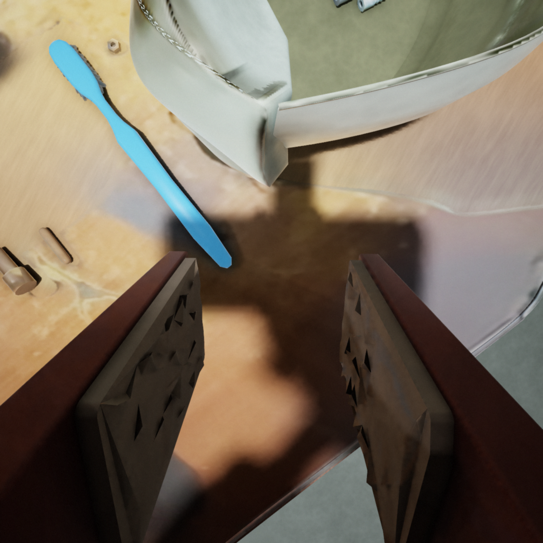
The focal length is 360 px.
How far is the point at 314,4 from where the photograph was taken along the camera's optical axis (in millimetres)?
235

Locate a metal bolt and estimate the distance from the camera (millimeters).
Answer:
(11, 272), 225 millimeters

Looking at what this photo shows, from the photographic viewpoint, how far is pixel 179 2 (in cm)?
10.8

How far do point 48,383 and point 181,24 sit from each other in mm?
114

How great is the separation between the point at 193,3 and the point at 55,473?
0.131 meters

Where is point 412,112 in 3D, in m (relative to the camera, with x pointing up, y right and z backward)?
(0.064, 0.057, -0.143)

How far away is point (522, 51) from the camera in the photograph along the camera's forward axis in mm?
121

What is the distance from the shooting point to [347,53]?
23.8 centimetres

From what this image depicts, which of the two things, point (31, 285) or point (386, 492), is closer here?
point (386, 492)

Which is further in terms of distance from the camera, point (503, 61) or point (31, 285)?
point (31, 285)

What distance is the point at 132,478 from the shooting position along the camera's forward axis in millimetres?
36

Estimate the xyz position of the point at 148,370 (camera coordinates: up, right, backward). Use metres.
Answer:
(-0.011, -0.014, -0.041)

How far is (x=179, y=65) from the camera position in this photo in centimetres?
11.4

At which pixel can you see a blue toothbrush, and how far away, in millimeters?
[71,56], 218 millimeters

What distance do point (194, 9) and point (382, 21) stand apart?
0.181m

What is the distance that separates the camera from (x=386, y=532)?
3.9cm

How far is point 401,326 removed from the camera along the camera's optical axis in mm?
43

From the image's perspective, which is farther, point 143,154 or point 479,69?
point 143,154

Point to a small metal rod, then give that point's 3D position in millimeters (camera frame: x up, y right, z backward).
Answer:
(58, 252), at (12, -140, -233)

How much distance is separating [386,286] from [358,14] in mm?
257
